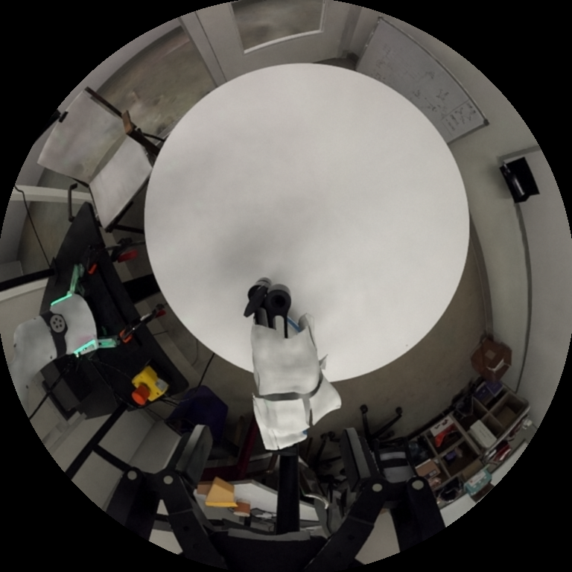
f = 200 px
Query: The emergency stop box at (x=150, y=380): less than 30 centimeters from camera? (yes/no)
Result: no
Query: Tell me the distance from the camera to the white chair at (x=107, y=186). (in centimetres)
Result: approximately 65.3 centimeters
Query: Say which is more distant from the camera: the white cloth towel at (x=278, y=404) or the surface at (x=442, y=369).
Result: the surface at (x=442, y=369)
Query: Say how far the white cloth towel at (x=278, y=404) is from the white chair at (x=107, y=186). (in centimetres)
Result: approximately 122.1 centimeters
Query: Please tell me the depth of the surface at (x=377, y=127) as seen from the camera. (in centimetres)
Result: approximately 34.7 centimeters
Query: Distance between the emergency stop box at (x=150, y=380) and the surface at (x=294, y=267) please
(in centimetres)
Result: approximately 43.2 centimeters
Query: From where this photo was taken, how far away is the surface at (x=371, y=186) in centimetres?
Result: approximately 38.3 centimeters
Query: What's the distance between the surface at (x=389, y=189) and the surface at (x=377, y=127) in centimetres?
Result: approximately 17.1 centimeters
